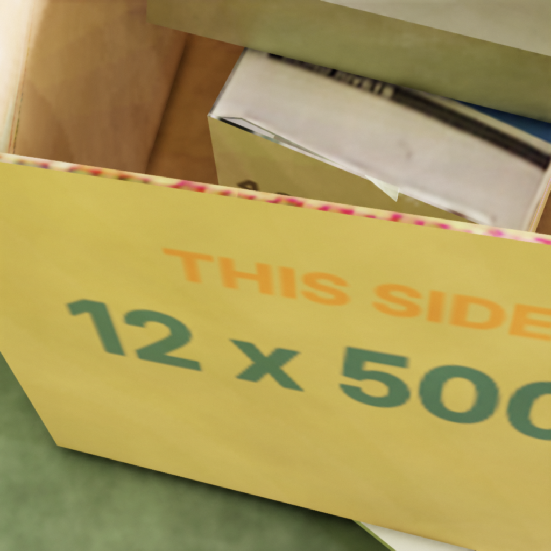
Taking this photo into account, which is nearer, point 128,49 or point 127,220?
point 127,220

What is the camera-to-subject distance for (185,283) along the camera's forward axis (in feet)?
1.280

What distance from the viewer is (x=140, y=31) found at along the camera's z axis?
56.4 cm

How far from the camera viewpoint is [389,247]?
0.348 m

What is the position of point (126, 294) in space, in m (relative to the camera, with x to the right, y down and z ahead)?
(-0.042, 0.005, 0.406)

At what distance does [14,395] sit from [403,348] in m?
0.235

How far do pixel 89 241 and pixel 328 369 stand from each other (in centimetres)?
8.6

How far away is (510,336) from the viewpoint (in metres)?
0.378

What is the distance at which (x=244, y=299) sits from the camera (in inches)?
15.43

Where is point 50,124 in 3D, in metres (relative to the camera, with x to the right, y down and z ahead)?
(-0.074, -0.050, 0.481)

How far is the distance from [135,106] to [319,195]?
0.097 metres

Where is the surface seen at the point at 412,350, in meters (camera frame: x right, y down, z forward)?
(0.038, 0.020, 0.398)

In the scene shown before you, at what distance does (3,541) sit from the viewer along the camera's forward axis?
1.842ft

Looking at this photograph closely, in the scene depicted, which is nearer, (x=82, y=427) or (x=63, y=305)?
(x=63, y=305)

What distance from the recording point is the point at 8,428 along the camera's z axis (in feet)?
1.901

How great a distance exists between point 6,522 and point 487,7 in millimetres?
268

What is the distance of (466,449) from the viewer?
1.490 ft

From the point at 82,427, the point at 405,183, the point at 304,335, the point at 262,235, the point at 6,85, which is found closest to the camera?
the point at 262,235

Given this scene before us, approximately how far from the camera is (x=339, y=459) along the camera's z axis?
1.614 ft

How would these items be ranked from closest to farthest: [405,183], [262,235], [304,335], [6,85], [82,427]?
1. [262,235]
2. [304,335]
3. [6,85]
4. [405,183]
5. [82,427]

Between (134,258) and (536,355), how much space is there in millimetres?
109

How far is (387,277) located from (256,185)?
0.184 m
